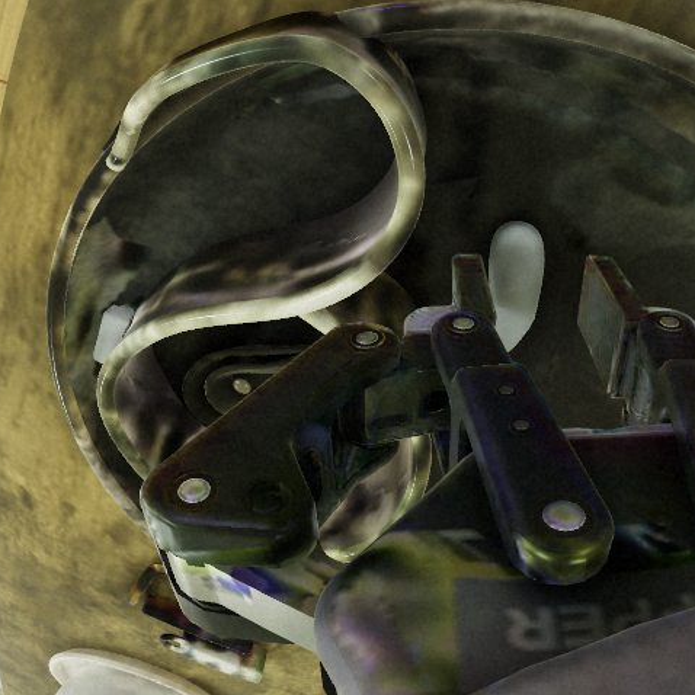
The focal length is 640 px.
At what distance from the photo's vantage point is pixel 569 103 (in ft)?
0.458

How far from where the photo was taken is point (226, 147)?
161mm

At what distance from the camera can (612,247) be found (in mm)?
170

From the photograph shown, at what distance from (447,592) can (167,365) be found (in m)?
0.169

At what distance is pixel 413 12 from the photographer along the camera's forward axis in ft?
0.374

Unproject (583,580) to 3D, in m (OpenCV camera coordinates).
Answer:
(0.026, 0.028, 0.068)

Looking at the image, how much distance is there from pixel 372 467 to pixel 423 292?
0.085 metres

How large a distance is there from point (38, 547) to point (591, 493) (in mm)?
384

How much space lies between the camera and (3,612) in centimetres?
46.1

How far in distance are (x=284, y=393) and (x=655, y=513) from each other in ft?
0.193

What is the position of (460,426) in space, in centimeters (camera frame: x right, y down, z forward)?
(1.8, 1.3, 10.0)

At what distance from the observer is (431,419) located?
4.88 inches

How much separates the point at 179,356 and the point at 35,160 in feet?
0.274

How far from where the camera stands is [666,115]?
132 mm

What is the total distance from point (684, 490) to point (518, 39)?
97mm

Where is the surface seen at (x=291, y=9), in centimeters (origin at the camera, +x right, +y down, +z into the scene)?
(-1.8, -8.9, 15.4)

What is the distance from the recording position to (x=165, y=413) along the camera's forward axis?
0.731ft

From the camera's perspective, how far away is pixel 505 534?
0.241ft
